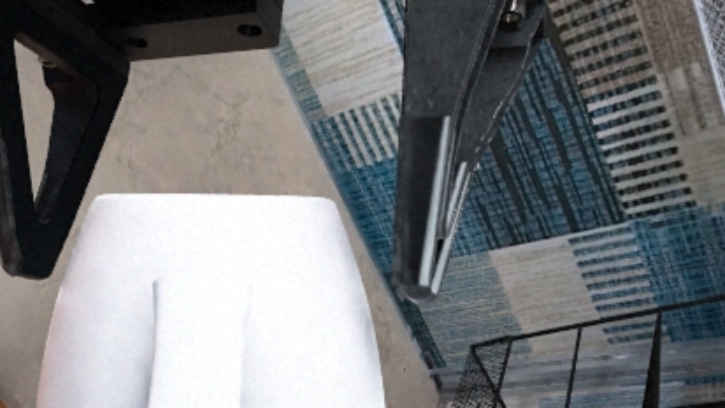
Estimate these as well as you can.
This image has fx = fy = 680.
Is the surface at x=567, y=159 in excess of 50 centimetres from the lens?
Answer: Yes.
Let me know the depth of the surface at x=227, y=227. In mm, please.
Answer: About 125 millimetres.
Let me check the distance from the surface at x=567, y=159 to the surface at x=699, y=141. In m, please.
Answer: About 0.111 metres.
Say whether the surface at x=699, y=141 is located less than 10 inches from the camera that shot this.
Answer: No.
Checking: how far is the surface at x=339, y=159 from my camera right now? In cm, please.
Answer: About 80.9 centimetres.
